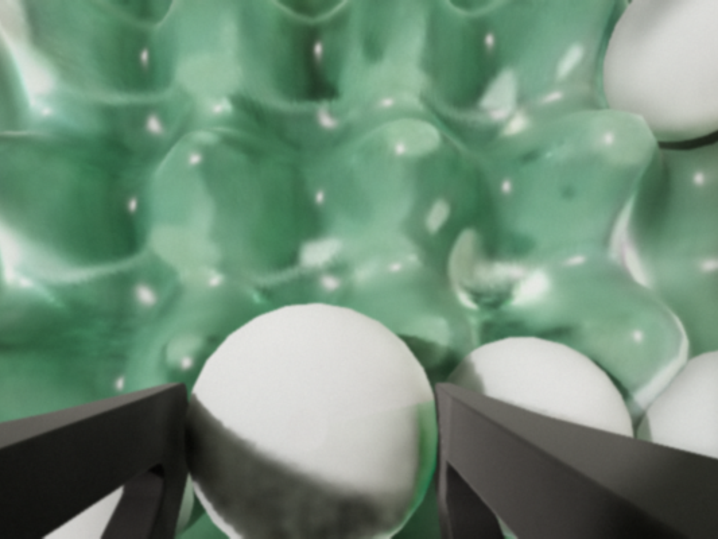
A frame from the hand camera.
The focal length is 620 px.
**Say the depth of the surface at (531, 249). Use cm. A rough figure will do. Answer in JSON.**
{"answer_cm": 17}

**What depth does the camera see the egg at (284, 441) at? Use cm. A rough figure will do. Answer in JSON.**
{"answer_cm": 8}

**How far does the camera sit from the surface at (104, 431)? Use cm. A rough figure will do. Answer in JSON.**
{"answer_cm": 7}

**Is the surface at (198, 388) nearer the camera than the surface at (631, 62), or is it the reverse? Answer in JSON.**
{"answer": "surface at (198, 388)"}

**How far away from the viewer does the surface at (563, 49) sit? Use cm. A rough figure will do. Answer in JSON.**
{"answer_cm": 17}

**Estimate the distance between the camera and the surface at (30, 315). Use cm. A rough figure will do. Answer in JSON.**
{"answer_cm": 15}

